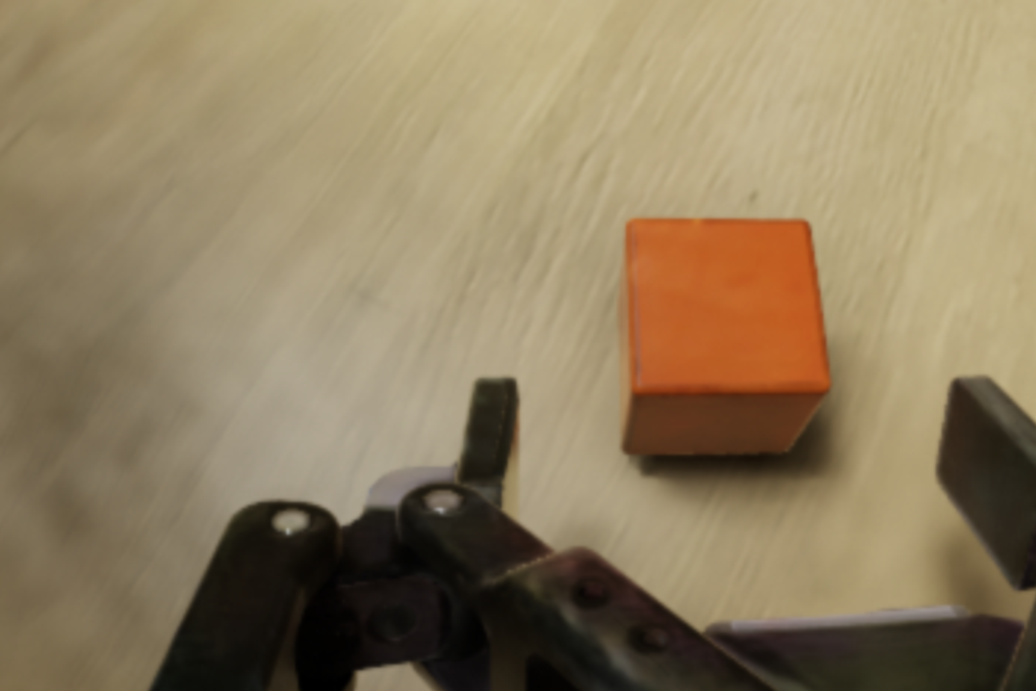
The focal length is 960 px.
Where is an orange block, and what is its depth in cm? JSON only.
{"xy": [695, 311], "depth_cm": 18.4}
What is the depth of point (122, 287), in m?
0.235
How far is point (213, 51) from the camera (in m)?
0.273
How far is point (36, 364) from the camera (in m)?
0.225
